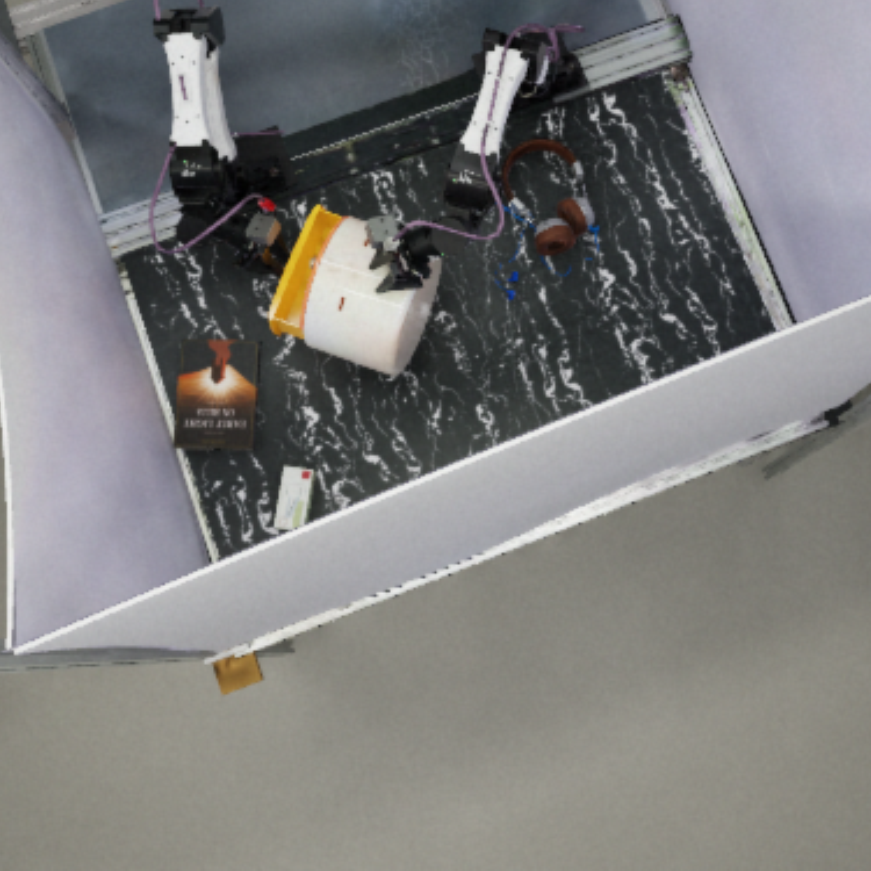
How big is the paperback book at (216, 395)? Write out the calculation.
True size ≈ 20.2 cm
Edges: (214, 447), (220, 339)
Size in the image = sqrt((220 - 214)^2 + (447 - 339)^2) = 108 px
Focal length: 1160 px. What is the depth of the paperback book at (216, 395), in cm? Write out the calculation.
Distance from the camera = focal length * true size / size in the image = 1160 * 20.2 / 108 = 217.0 cm
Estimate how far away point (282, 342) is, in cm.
215.1
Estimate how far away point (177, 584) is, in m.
1.15
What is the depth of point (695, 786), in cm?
271.5
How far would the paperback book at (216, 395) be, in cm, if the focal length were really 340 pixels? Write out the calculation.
Distance from the camera = focal length * true size / size in the image = 340 * 20.2 / 108 = 63.6 cm
